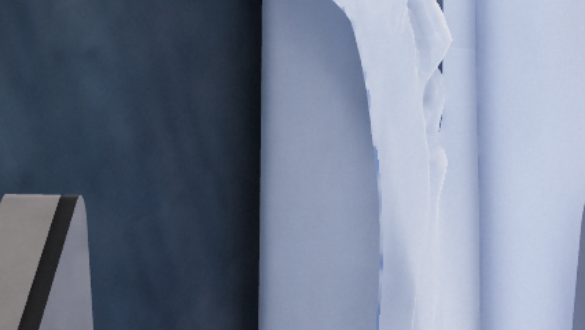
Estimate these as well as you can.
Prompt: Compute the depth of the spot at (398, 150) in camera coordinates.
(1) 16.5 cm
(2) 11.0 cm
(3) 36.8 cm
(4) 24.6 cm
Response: (1) 16.5 cm

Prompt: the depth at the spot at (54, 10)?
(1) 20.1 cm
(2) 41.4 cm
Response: (1) 20.1 cm

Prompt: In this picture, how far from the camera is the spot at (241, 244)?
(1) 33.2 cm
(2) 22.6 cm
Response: (2) 22.6 cm

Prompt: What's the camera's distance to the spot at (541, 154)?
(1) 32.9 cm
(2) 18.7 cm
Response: (2) 18.7 cm

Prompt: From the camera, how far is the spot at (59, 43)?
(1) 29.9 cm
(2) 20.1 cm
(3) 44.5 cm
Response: (2) 20.1 cm

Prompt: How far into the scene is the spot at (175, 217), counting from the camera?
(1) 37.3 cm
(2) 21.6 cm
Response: (2) 21.6 cm

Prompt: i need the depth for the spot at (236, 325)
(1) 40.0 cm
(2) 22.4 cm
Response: (2) 22.4 cm

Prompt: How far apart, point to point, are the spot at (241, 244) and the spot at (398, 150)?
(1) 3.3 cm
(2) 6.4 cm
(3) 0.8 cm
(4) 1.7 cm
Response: (2) 6.4 cm

